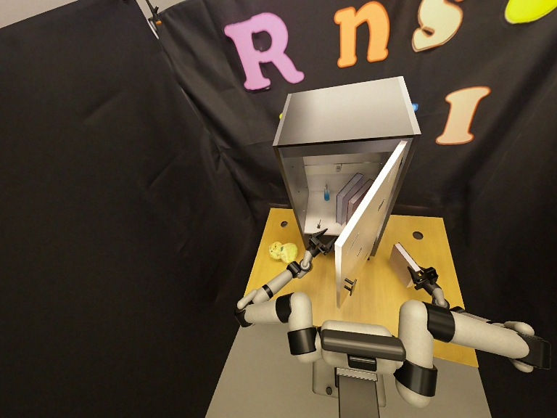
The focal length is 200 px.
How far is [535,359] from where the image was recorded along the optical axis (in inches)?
19.28

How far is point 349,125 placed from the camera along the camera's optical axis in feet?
1.96

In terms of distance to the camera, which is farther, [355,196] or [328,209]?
[328,209]

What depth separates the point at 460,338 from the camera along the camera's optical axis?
0.51 m

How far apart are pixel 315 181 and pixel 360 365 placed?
0.90m

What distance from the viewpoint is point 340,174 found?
1.10m

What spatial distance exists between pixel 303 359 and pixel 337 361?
0.10m

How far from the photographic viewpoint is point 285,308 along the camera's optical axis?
26.17 inches

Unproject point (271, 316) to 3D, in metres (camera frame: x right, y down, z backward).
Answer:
(-0.024, 0.371, -0.691)

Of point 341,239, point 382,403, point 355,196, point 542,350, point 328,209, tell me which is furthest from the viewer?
point 382,403

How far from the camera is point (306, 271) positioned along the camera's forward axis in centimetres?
93.3

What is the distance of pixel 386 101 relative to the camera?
0.62 m

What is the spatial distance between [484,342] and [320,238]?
836 mm

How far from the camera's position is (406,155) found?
57.4 centimetres

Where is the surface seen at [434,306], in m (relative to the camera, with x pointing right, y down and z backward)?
(0.430, 0.269, -0.554)

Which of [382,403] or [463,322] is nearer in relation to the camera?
[463,322]

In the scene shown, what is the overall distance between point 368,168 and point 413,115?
0.48m
